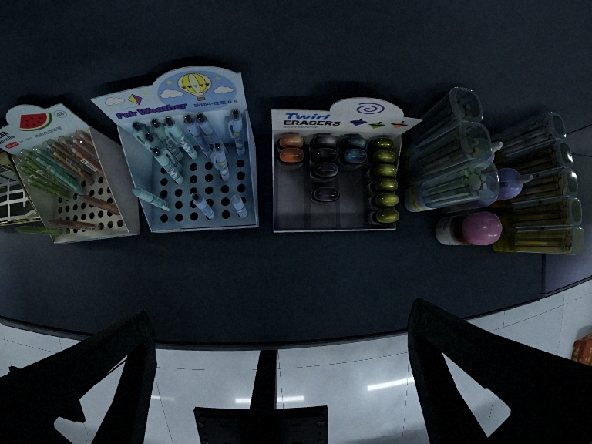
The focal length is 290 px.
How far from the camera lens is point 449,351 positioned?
6.9 centimetres

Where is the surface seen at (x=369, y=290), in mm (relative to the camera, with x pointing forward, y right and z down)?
(420, 111, 104)

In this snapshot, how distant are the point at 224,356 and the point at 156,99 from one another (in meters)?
1.617

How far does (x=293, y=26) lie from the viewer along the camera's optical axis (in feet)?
0.627

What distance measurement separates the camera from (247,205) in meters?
0.381

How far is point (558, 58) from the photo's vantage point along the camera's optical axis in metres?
0.172

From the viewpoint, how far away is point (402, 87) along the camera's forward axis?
0.948 ft

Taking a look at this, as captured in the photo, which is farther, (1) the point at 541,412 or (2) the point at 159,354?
(2) the point at 159,354

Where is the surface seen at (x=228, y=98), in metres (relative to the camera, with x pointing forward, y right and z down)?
(0.260, -0.065, -0.120)

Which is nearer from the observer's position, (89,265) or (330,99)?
(330,99)

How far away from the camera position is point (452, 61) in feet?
0.738

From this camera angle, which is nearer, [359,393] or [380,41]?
[380,41]

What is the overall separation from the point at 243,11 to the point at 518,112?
15.26 inches

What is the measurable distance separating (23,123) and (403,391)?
2089 mm

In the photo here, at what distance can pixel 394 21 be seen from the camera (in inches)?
7.10

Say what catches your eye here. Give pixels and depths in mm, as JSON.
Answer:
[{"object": "mint green pen", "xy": [178, 132], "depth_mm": 300}, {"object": "green mechanical pencil", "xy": [35, 230], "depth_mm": 289}, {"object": "teal pencil", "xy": [54, 172], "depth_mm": 273}, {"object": "translucent pencil", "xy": [69, 147], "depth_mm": 264}]

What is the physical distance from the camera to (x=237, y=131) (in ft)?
1.023

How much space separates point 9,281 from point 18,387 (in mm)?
624
